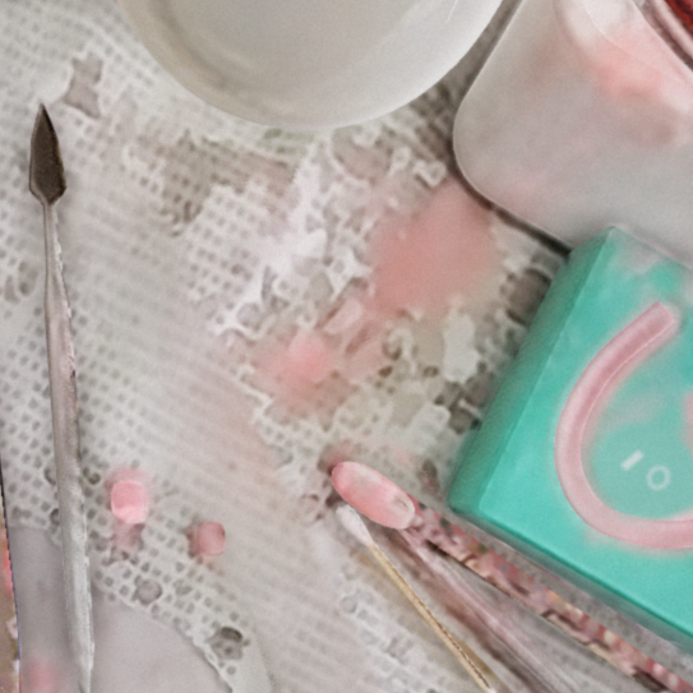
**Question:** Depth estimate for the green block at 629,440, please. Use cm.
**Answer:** 16.1

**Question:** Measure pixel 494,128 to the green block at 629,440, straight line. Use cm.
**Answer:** 7.8

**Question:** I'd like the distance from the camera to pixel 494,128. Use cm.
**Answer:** 17.1

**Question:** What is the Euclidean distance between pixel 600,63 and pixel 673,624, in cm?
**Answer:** 11.8

